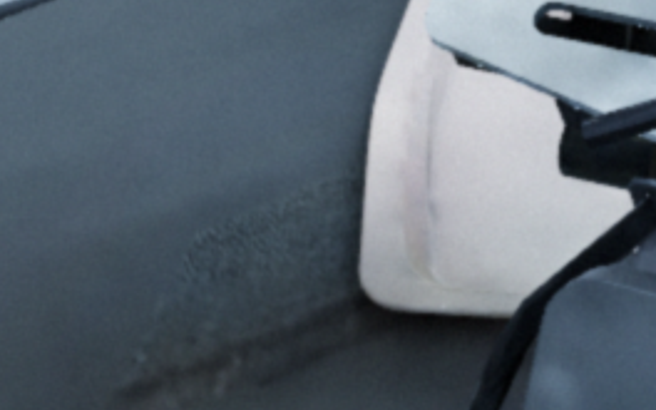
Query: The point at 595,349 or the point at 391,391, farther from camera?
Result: The point at 391,391.
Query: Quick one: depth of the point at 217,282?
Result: 58.0 centimetres.
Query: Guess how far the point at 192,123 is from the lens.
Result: 61.7 centimetres.
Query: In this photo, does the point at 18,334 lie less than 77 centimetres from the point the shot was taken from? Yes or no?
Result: Yes.
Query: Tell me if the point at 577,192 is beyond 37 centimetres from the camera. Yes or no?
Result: Yes.
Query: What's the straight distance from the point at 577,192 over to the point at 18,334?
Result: 16.1 centimetres.
